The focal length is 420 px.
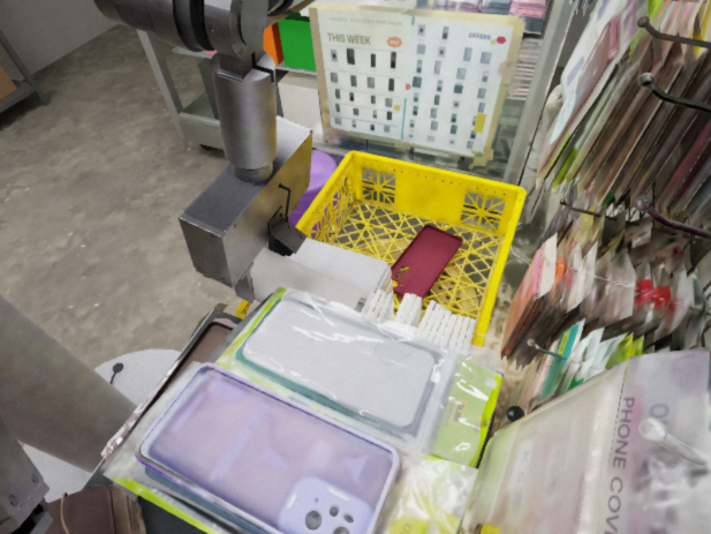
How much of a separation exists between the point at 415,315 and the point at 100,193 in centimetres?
203.4

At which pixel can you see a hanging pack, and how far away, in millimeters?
(622,30), 406 millimeters

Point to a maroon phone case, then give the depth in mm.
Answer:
(428, 249), 767 mm

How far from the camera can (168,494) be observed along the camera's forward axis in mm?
285

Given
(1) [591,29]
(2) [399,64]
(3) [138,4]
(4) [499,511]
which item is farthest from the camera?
(2) [399,64]

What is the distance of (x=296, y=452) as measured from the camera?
29.6 cm

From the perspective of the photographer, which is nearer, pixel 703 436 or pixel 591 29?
pixel 703 436

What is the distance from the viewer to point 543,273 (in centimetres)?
55.2

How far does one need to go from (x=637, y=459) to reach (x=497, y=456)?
0.143 meters

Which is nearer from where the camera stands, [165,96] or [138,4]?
[138,4]

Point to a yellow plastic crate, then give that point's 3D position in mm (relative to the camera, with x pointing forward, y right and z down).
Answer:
[431, 194], at (778, 139, -133)

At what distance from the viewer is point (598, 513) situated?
6.39 inches

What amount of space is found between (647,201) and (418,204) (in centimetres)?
60.9

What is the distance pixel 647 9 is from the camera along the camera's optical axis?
36.7 centimetres

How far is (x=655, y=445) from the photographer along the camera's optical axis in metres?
0.160

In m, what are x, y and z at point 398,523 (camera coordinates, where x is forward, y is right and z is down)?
(0.267, 0.027, 0.162)

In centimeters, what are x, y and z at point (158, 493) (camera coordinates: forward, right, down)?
(28.6, -13.5, 15.5)

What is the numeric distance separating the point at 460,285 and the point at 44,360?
27.02 inches

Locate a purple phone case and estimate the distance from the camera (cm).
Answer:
[265,454], 29.5 cm

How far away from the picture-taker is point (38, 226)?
1902 mm

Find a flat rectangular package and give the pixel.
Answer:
(406, 382)

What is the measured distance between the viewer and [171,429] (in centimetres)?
30.8
